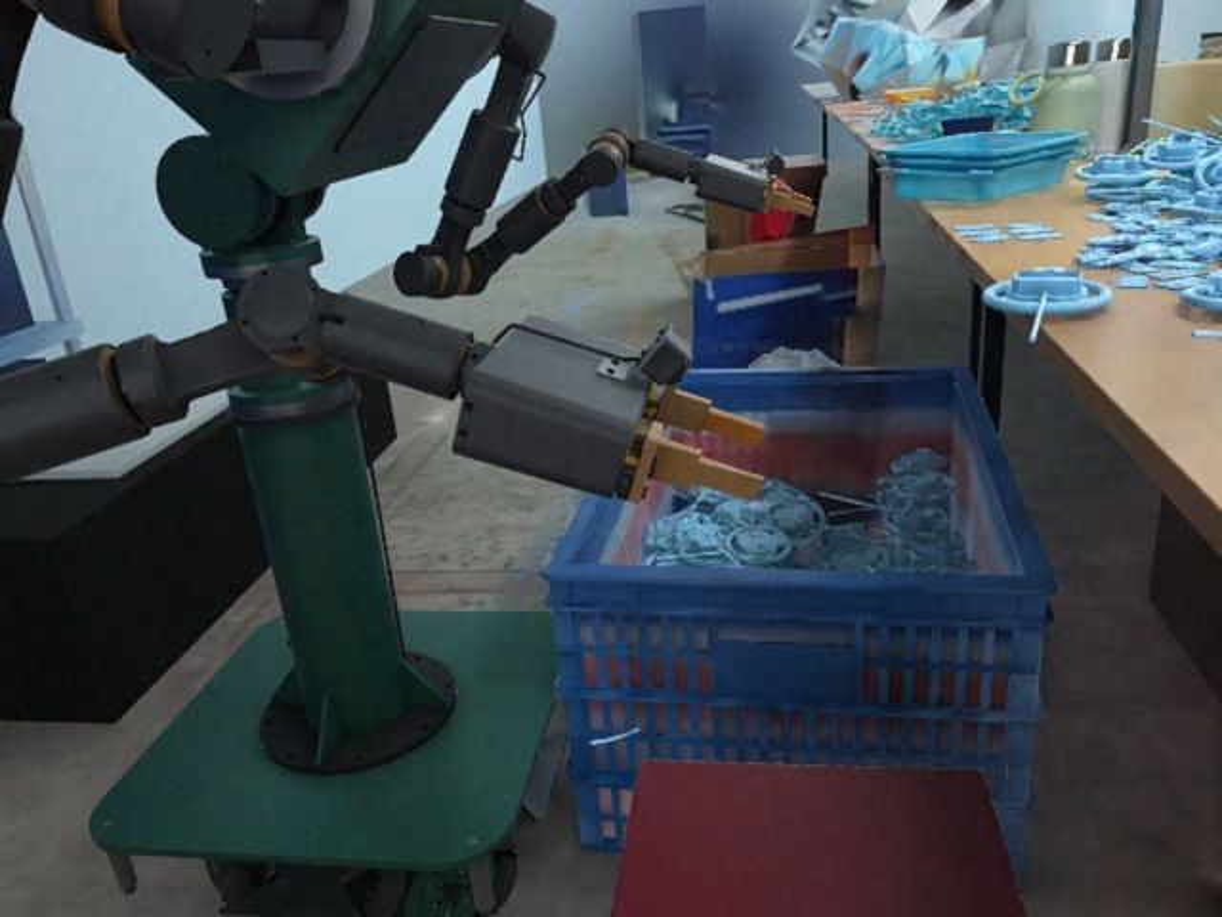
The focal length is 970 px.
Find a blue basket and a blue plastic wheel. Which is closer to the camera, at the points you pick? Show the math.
Blue basket: pixel (932, 174), depth ≈ 146.2 cm
Blue plastic wheel: pixel (1180, 191), depth ≈ 127.4 cm
Comparison: 127.4 < 146.2
Answer: blue plastic wheel
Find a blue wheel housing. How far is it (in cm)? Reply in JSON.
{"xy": [1035, 295], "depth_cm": 84.5}
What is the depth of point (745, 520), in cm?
162.3
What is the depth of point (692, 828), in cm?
74.8
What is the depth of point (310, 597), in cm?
112.0
